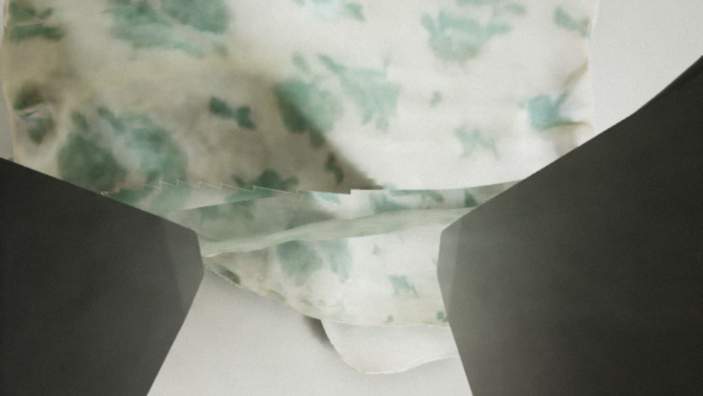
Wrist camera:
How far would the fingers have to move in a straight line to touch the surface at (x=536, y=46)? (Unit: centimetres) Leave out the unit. 7
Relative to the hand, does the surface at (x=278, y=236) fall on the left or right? left
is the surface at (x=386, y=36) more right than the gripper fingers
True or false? True
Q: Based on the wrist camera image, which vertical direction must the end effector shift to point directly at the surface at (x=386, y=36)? up
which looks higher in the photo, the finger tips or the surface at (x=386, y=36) The surface at (x=386, y=36)
